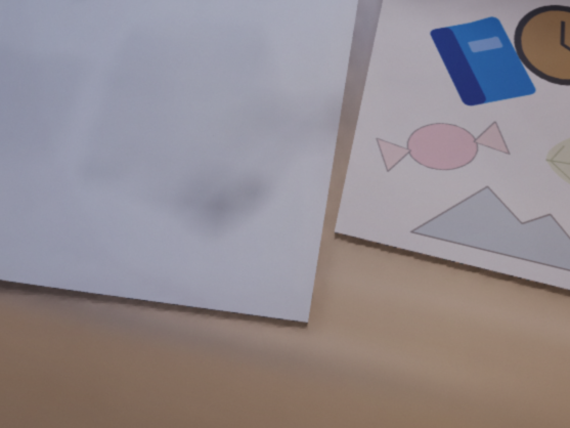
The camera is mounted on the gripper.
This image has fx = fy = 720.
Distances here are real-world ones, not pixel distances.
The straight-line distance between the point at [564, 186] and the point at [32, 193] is 214 mm.
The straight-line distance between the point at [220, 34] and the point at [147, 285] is 121 mm.
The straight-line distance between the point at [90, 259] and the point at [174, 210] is 37 mm.
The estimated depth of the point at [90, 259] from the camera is 282 mm.
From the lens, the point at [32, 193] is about 295 mm away.
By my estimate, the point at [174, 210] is 290 mm from the camera.
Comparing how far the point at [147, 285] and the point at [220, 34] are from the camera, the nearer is the point at [147, 285].
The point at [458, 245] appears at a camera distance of 278 mm.
